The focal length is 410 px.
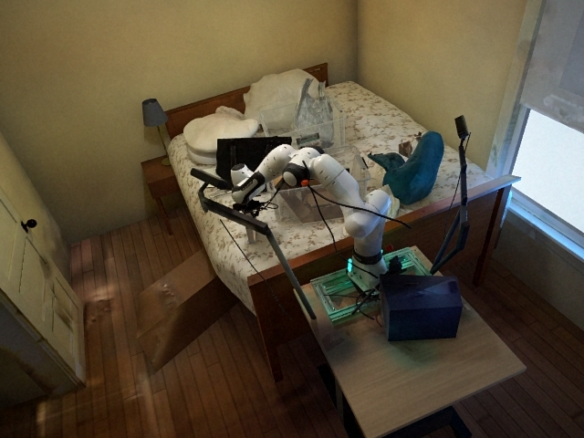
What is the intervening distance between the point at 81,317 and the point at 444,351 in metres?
2.403

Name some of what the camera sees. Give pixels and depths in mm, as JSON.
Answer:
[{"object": "dark blue box", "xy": [421, 305], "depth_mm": 1528}, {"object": "teal bag", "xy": [418, 175], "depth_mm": 2182}, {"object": "cardboard box", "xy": [172, 316], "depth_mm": 2402}, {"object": "grey plastic bag", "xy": [304, 110], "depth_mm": 2809}, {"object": "bedside lamp", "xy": [152, 108], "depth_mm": 2972}]

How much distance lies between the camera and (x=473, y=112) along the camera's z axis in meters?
2.619

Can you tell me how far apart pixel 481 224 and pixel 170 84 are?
239.6 cm

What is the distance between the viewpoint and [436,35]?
268.3cm

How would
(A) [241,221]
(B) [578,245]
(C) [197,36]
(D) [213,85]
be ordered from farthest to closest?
(D) [213,85], (C) [197,36], (B) [578,245], (A) [241,221]

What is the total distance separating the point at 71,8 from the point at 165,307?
1987 mm

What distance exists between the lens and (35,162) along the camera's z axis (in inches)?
119.67

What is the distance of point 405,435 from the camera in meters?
1.868

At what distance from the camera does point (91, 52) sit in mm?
2798

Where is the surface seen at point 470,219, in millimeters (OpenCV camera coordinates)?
(984, 3, 2268)

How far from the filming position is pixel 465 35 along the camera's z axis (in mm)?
2464

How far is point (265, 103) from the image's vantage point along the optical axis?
10.251 ft

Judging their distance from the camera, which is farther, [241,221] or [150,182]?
[150,182]

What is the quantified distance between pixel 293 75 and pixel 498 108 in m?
1.541

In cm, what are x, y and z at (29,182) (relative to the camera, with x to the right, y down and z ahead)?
(-194.8, -26.8, 305.4)

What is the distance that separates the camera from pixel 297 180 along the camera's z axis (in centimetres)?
161.6

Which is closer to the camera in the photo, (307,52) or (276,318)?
(276,318)
